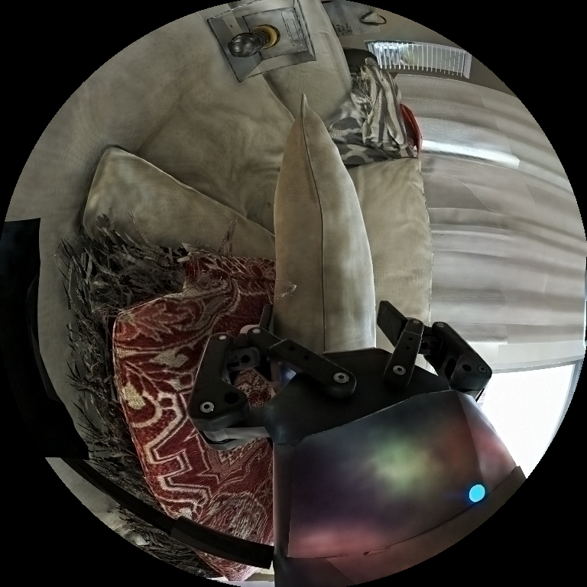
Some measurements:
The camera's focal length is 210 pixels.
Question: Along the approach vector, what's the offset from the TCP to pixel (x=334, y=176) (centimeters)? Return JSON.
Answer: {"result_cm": 0.7}

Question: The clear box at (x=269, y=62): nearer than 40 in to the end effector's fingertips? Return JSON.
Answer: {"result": true}

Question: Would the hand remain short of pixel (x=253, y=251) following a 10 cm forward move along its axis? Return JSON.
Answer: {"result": false}

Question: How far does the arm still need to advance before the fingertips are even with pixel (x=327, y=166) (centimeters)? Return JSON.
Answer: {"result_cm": 1.0}

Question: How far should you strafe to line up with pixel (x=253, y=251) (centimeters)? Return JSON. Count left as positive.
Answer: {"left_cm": 6.5}

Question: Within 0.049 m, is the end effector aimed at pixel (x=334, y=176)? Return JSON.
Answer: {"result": false}

